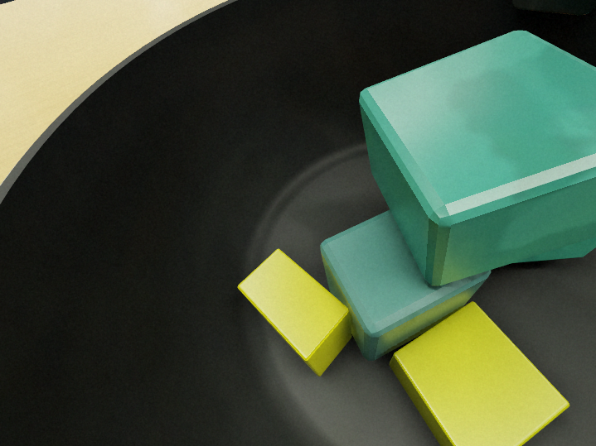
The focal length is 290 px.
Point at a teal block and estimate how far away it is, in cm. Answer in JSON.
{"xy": [501, 180], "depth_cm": 4.0}
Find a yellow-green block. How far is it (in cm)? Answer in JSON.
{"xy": [493, 411], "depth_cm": 6.1}
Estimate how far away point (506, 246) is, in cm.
5.1
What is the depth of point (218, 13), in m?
0.09
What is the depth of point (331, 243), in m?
0.07
